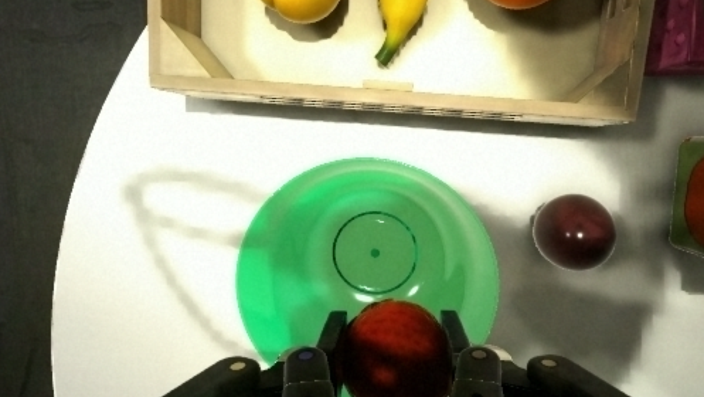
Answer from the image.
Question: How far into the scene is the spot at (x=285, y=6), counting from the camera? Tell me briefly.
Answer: I'd estimate 25.4 centimeters.

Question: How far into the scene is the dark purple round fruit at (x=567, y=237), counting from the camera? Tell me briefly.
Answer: I'd estimate 24.8 centimeters.

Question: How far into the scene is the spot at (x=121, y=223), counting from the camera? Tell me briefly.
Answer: I'd estimate 33.9 centimeters.

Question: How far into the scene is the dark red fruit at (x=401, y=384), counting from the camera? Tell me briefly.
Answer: I'd estimate 13.3 centimeters.

